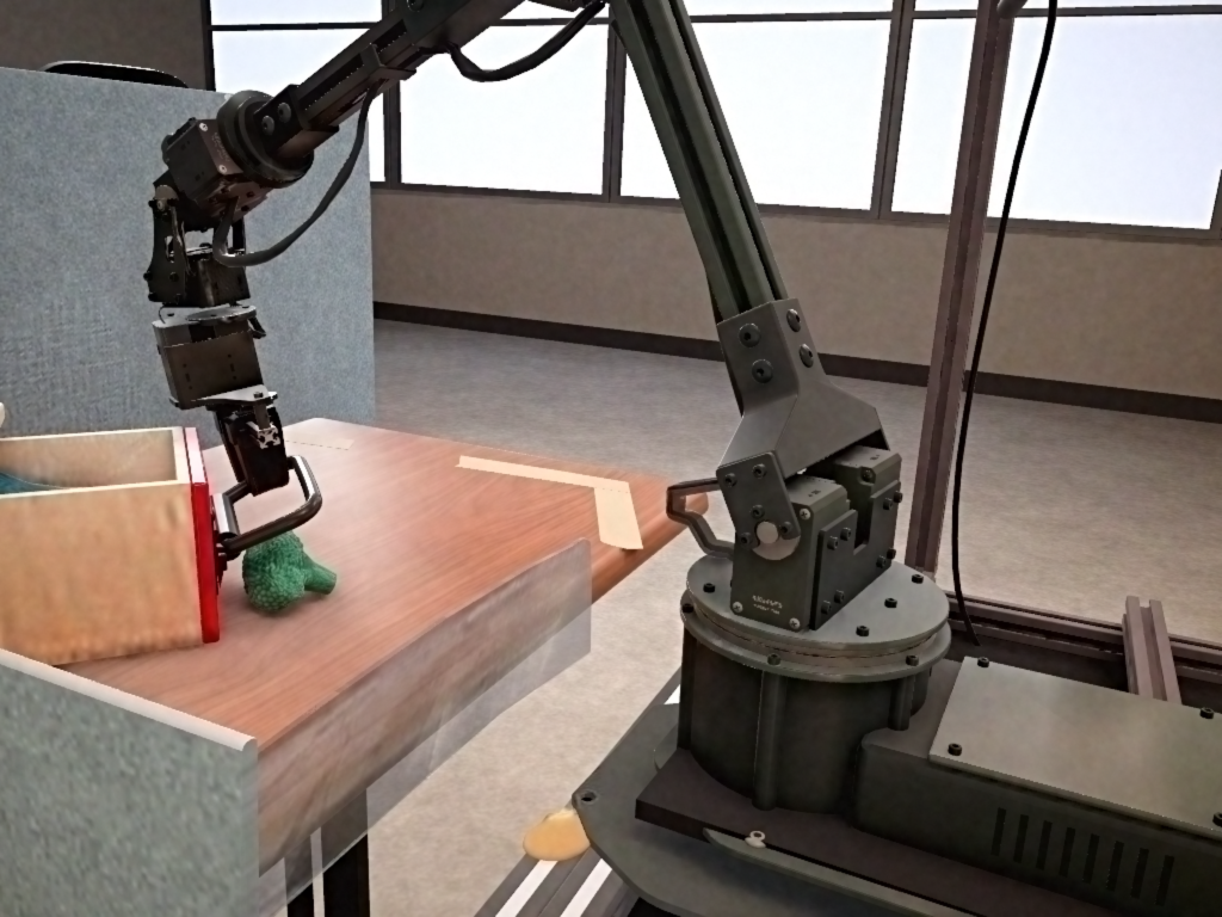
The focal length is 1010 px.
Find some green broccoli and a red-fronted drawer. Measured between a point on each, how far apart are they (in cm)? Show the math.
Green broccoli: at (290, 567), depth ≈ 55.0 cm
Red-fronted drawer: at (153, 553), depth ≈ 50.0 cm
Difference across the image ≈ 5.4 cm
Depth difference = 55.0 - 50.0 = 5.0 cm
Distance = sqrt(difference across the image^2 + depth difference^2) = sqrt(5.4^2 + 5.0^2) = 7.4 cm
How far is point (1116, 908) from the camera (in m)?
0.324
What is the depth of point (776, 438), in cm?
34.6
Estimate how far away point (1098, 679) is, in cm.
61.6
